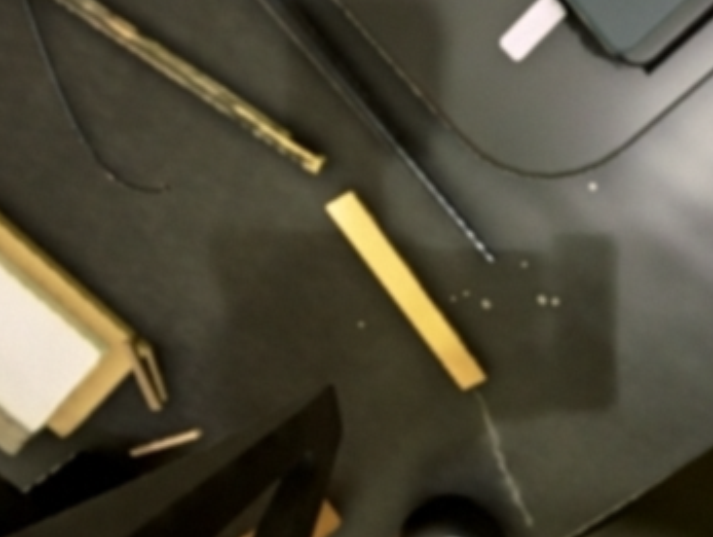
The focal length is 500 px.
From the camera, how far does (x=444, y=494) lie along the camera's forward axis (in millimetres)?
221

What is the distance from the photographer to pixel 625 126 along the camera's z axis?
0.132 m

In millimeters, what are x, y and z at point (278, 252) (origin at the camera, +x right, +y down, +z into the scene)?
(-21, -6, 214)

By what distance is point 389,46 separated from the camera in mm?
155

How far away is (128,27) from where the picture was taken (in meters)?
0.203

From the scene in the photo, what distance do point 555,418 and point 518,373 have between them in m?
0.025

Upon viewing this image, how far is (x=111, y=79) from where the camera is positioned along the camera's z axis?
8.58 inches

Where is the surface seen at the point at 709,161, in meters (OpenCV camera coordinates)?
(0.119, -0.036, 0.139)

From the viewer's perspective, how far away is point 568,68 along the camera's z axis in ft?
0.442

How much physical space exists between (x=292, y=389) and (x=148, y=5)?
0.490 feet

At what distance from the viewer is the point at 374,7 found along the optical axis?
153mm

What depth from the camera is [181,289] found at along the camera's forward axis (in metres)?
0.237

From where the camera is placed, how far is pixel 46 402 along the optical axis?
0.265 m

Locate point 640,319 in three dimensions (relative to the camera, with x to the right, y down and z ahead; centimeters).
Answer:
(10.7, 2.0, 16.4)
